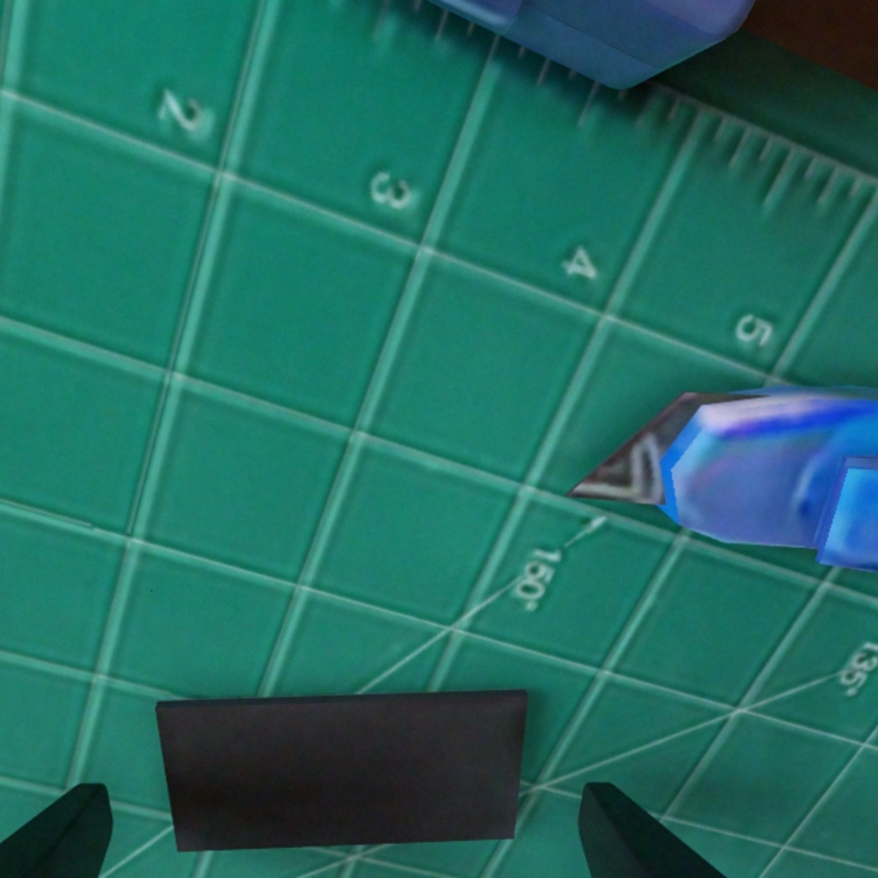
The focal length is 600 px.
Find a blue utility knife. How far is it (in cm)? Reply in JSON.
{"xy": [767, 464], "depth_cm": 7.3}
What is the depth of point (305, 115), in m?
0.069
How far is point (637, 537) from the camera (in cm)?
8.8
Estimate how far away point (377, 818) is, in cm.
10.1
